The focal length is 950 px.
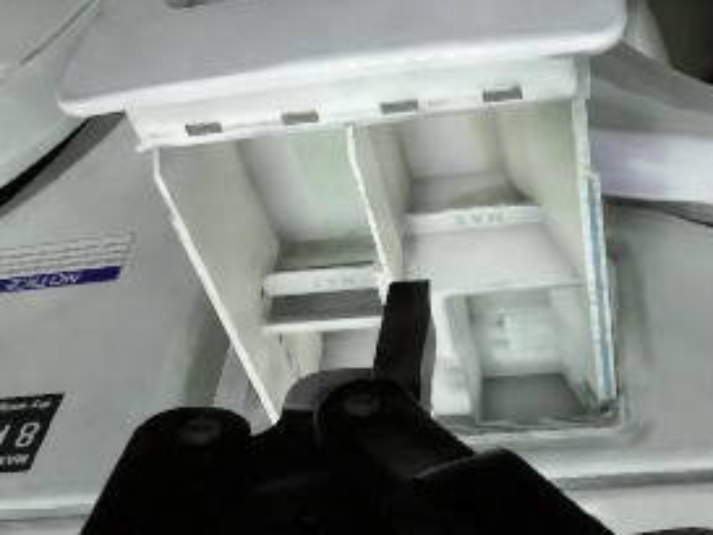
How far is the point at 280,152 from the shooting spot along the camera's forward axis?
320 mm

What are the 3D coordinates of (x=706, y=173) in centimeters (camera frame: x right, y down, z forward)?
(12.9, -3.5, 33.8)

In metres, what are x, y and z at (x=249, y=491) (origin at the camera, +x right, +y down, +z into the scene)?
(-0.012, 0.026, 0.109)

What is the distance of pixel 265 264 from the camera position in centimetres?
33.4

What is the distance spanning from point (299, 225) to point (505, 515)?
0.861ft

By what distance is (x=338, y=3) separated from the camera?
0.763ft

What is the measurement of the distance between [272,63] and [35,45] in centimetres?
30.0

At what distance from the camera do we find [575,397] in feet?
1.101

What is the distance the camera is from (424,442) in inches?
4.16

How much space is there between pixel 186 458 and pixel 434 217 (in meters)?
0.197

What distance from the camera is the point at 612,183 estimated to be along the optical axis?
362 millimetres

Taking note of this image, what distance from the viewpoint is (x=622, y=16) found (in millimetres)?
207

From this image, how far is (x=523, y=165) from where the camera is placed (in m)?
0.288

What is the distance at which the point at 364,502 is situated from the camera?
115 mm

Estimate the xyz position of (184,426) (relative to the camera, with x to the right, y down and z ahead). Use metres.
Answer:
(-0.020, 0.018, 0.112)
